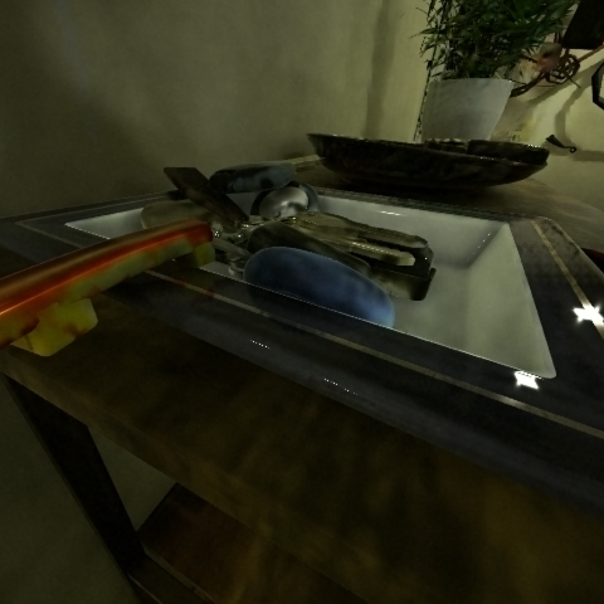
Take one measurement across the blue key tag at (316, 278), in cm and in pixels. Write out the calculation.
True span ≈ 3.1 cm
Endpoints: (249, 257), (392, 303)
Apparent span = √((392 - 249)² + (303 - 257)²) = 150 px
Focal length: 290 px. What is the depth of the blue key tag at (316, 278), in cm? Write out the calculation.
Depth = focal length × true span / apparent span = 290 × 3.1 / 150 = 6.0 cm
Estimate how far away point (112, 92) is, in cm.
18.9
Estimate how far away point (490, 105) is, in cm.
61.2
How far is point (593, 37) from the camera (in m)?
0.129
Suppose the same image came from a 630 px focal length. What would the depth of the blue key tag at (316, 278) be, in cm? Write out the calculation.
Depth = focal length × true span / apparent span = 630 × 3.1 / 150 = 13.0 cm
